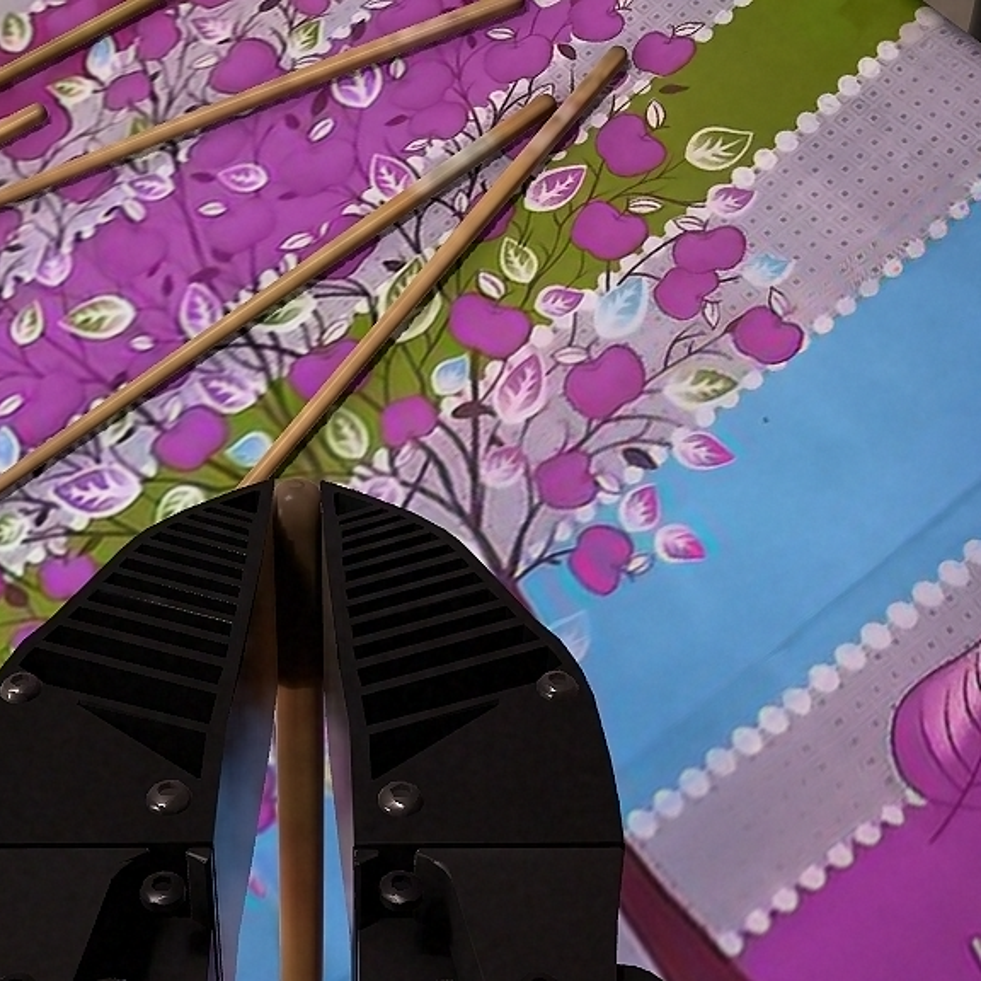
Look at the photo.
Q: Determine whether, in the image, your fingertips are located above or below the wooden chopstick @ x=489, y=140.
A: The fingertips appear below the wooden chopstick @ x=489, y=140 in the image.
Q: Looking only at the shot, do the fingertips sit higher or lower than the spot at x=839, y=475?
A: In the shot, the fingertips appear lower than the spot at x=839, y=475.
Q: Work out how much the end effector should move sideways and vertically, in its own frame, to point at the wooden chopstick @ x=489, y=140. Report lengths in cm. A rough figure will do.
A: Go 6 centimeters to the right and 3 centimeters down.
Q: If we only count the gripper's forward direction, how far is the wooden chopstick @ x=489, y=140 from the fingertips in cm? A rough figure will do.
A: The wooden chopstick @ x=489, y=140: 30 centimeters.
